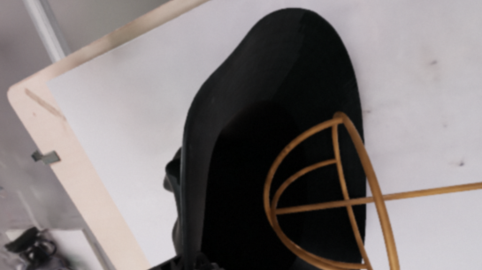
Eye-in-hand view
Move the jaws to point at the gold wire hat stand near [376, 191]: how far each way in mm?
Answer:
The offset is 108 millimetres to the right and 19 millimetres up.
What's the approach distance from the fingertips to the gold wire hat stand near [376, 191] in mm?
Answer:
The gold wire hat stand near [376, 191] is 39 millimetres ahead.
